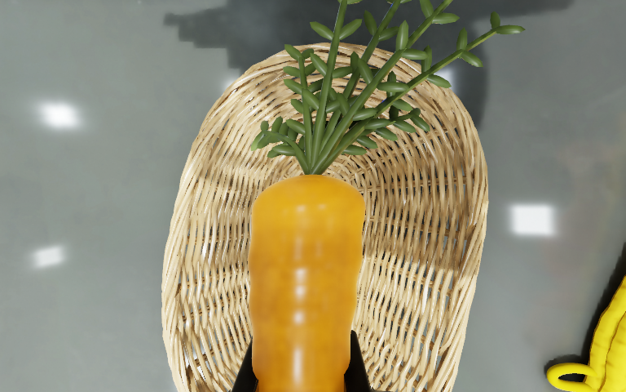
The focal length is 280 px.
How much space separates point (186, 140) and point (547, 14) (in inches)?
10.26

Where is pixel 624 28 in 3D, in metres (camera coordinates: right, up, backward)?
(0.211, 0.113, -0.191)

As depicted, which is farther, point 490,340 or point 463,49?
point 490,340

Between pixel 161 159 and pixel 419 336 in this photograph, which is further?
pixel 161 159

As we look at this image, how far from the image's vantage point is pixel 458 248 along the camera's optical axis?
15.0 cm

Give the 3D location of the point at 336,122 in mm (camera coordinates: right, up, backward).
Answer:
(8, 24, -92)

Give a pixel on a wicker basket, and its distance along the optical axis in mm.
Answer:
(449, 362), 141 mm

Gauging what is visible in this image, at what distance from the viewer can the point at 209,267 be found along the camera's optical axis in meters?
0.167

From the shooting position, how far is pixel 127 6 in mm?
190

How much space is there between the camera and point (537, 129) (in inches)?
7.70

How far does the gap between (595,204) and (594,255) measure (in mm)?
36

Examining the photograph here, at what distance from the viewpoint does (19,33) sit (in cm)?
19.2

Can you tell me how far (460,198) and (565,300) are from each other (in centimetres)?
13.7

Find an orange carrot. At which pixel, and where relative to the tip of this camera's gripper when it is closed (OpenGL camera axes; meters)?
[319,285], offset (0.005, 0.036, 0.030)

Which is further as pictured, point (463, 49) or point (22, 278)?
point (22, 278)

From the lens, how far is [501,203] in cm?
19.9

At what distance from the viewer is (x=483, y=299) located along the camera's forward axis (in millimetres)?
204

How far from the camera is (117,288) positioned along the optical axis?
20.4 cm

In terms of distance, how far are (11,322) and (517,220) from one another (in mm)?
375
